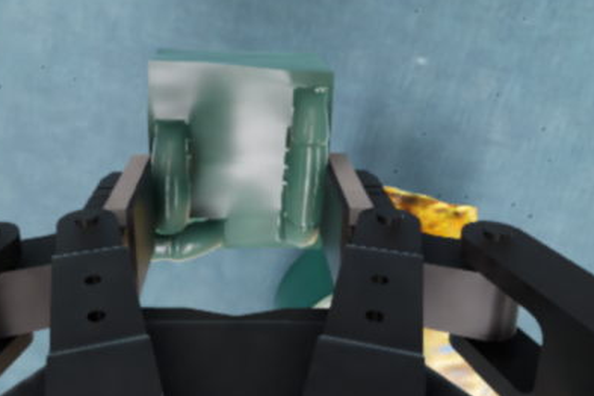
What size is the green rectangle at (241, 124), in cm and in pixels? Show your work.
Actual span ≈ 5.6 cm
Edges: (241, 51), (241, 247)
Span in pixels = 247 - 51 = 196 px
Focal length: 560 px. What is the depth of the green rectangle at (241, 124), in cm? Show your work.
Distance = focal length × actual span / span in pixels = 560 × 5.6 / 196 = 16.0 cm
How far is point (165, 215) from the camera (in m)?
0.143
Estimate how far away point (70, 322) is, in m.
0.074
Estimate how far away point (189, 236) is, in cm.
14.8
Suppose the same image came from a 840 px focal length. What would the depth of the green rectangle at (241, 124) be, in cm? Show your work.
Distance = focal length × actual span / span in pixels = 840 × 5.6 / 196 = 24.0 cm
